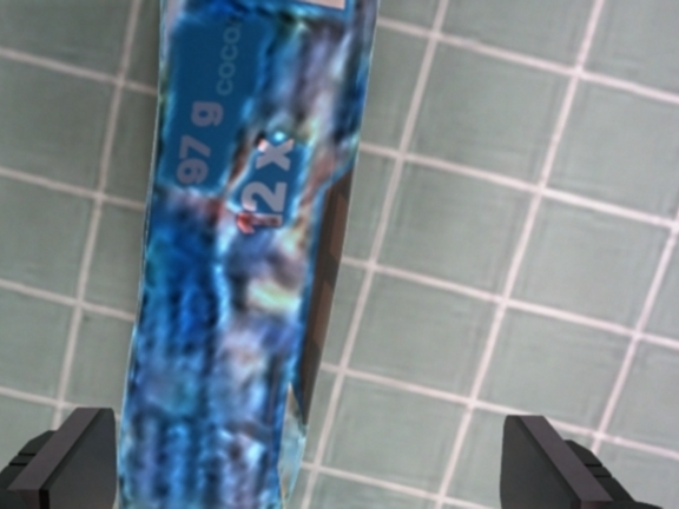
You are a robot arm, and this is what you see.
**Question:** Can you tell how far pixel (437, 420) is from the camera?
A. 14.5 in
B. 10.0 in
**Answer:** B

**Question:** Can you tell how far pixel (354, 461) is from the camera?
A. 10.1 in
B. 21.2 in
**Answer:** A

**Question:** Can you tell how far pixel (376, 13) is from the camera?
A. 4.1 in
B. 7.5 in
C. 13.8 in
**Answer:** B

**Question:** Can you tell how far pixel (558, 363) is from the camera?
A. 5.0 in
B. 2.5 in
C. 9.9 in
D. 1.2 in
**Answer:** C

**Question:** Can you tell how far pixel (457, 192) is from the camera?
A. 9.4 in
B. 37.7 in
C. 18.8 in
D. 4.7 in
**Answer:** A

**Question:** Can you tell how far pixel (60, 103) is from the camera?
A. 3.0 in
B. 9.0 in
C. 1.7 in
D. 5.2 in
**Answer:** B

